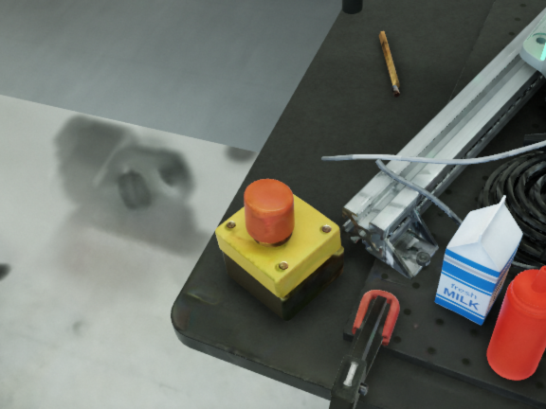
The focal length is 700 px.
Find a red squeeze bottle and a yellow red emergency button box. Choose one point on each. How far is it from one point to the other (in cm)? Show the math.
Red squeeze bottle: pixel (519, 346), depth: about 47.1 cm
Yellow red emergency button box: pixel (289, 271), depth: about 52.8 cm
Difference across the image: about 15.5 cm
Depth difference = 52.8 - 47.1 = 5.7 cm
Distance = sqrt(difference across the image^2 + depth difference^2) = sqrt(15.5^2 + 5.7^2) = 16.5 cm
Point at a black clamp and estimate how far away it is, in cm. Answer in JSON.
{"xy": [343, 392], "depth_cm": 47.4}
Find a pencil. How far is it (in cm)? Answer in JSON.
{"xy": [382, 38], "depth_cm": 76.7}
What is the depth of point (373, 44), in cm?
77.7
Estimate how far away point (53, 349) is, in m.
1.387
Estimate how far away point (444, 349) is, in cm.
52.6
